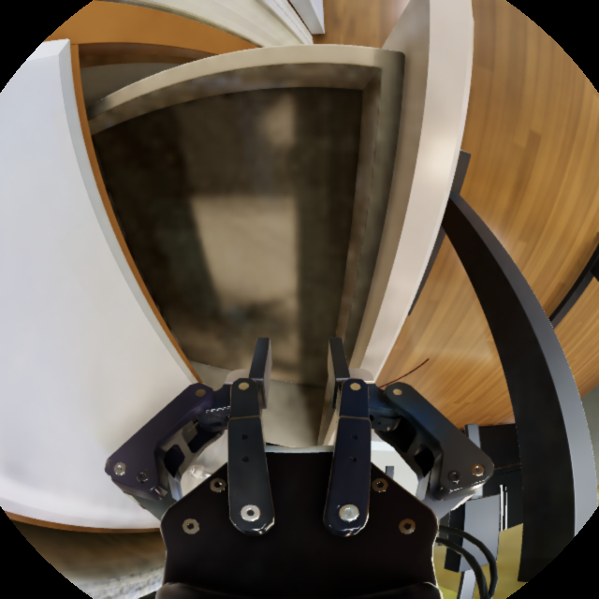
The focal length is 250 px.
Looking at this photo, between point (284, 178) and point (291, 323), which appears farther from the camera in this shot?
point (291, 323)

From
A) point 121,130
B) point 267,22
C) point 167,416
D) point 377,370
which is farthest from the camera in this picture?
point 121,130

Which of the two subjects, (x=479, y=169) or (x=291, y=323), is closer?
(x=291, y=323)

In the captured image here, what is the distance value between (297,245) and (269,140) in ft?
0.49

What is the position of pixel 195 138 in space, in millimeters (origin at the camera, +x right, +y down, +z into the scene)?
(-131, -203, 250)

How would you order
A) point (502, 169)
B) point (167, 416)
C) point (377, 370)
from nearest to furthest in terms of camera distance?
point (167, 416)
point (377, 370)
point (502, 169)

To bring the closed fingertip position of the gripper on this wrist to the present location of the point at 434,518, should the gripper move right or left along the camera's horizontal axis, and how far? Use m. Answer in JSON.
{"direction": "right", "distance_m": 0.040}

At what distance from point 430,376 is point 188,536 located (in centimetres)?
166.3

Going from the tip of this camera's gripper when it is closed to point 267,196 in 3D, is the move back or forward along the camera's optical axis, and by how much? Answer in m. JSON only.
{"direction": "forward", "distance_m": 0.150}

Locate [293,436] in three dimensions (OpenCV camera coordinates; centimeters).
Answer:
(-1.4, 32.5, 53.4)

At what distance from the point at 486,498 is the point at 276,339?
0.45 meters

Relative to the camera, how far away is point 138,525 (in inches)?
3.71

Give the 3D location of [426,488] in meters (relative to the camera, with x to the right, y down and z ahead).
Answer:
(0.044, 0.065, 0.061)

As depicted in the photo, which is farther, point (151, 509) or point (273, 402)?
point (273, 402)

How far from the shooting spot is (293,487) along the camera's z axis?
6.1cm

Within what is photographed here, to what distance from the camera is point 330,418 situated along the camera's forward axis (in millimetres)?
329

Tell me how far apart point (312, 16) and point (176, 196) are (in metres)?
0.49

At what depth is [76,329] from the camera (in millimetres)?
74

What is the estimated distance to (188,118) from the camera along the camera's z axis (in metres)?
0.23

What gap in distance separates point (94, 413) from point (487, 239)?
594 millimetres

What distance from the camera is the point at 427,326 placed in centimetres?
109.3

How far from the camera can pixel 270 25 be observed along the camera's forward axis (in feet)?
0.63

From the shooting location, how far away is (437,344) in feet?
3.85

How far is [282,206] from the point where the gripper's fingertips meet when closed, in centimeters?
21.8

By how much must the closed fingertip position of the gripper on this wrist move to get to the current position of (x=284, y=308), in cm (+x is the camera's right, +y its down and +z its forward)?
(-2.6, -1.5, 29.2)

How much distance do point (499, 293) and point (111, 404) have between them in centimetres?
49.0

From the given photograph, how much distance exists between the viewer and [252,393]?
9.7 centimetres
